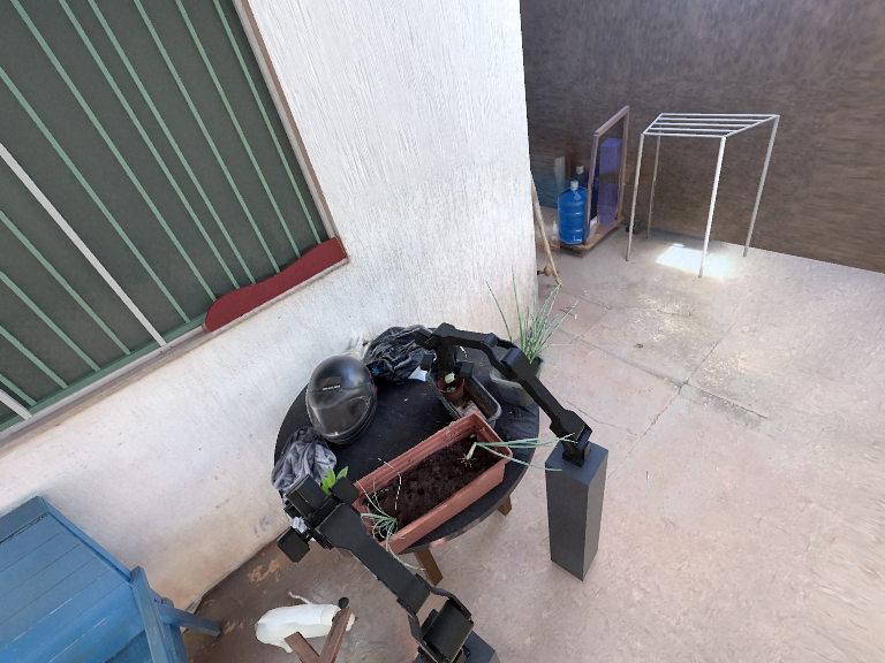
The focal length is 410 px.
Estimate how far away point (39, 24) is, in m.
1.01
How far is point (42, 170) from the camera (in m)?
1.10
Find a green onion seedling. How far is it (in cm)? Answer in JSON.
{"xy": [466, 460], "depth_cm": 119.7}
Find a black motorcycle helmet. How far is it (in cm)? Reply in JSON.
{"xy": [334, 414], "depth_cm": 137.4}
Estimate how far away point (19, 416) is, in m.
1.24
